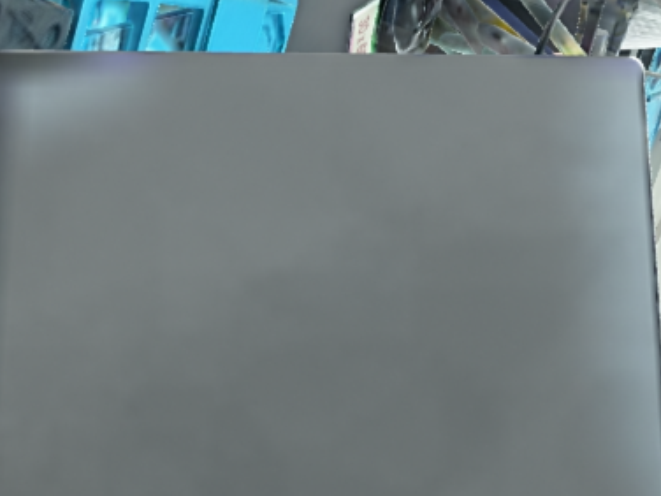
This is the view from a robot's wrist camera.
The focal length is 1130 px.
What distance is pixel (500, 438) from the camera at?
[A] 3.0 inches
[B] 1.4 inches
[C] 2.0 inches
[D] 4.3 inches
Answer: D
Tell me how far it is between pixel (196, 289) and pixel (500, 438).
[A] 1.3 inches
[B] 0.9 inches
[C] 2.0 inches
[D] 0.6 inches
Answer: A
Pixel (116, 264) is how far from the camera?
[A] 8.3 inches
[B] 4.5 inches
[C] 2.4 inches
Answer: B
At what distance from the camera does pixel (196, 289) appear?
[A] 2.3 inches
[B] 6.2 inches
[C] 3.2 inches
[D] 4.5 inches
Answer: D
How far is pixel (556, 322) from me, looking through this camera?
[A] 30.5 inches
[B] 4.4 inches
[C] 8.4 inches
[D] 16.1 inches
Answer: B
